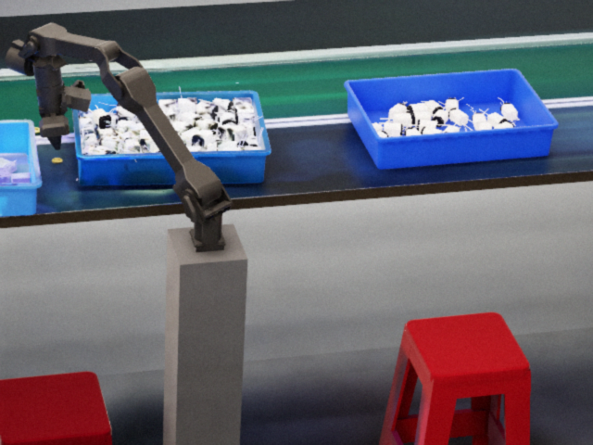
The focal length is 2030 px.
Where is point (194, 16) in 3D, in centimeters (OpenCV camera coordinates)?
(-25.6, -51.5, 507.9)

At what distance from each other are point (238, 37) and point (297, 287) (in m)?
0.73

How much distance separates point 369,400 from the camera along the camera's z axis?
492.6 cm

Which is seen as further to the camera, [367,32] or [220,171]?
[367,32]

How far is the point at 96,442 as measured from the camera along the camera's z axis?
4.08m

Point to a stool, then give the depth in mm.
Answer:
(444, 347), 4401 mm

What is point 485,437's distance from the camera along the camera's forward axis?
186.83 inches

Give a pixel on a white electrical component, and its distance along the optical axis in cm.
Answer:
(198, 140), 436.1 cm

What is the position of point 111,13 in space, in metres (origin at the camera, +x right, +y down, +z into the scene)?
(-0.461, -0.521, 5.069)

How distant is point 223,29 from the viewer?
5.02m

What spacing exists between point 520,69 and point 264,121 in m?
0.79

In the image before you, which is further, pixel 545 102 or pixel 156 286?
pixel 156 286

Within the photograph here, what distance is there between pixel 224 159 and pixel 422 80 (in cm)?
58.7

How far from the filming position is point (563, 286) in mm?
5410

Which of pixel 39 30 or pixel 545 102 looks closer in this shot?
pixel 39 30

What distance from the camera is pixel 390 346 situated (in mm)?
5131

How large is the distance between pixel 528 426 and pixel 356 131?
2.529 feet

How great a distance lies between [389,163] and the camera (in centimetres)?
445.2

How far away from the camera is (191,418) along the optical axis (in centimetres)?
429.6
